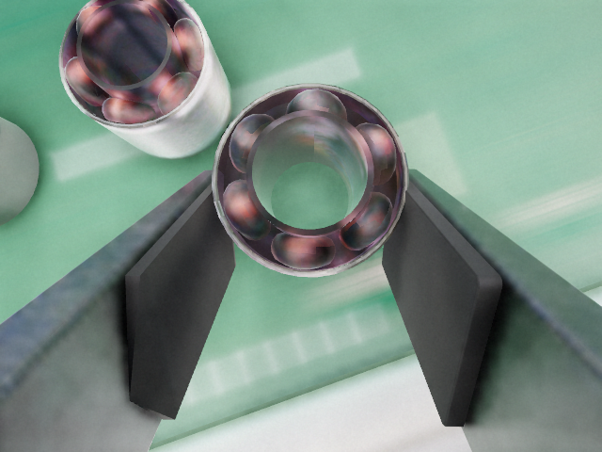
checking depth order, point (427, 126) or the stator at pixel (242, 153) nearer the camera?
stator at pixel (242, 153)
What is the distance between the camera and point (279, 328)? Measure in centimeters. Number only.
12.3
If I'm looking through this camera, how far away is point (382, 69)? Measure in centimeters. Number only.
13.2
In the actual world, the stator at pixel (242, 153) is how far from point (569, 265)? Measure in centimeters. Number only.
12.5
In this picture, how far from the camera is point (46, 283)? Measure in centimeters. Number only.
12.6
